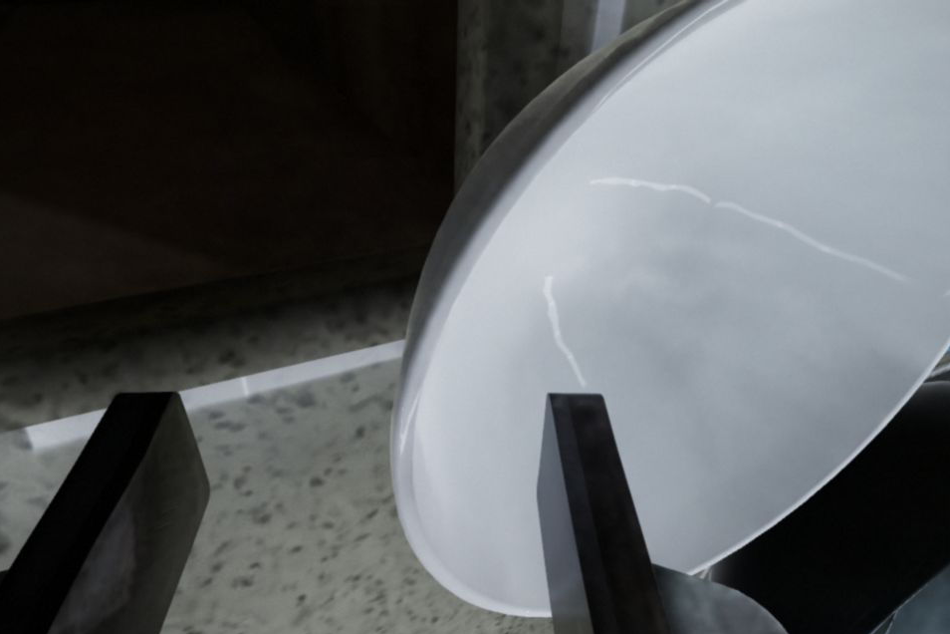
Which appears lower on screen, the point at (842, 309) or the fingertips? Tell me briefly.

The fingertips are lower in the shot.

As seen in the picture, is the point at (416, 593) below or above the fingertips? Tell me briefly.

The point at (416, 593) appears below the fingertips in the picture.

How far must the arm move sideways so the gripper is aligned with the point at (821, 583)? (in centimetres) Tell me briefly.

Maybe 12.8 cm to the right.

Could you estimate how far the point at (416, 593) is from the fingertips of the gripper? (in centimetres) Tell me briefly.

14.7 cm away.

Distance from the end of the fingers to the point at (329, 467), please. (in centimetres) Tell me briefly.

About 8.2 cm straight-line.

